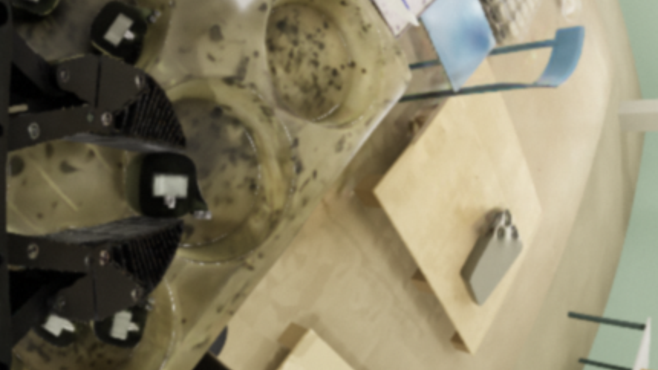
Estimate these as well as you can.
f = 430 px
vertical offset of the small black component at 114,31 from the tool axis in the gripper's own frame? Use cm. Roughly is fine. up: 8
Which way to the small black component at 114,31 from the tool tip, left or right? left
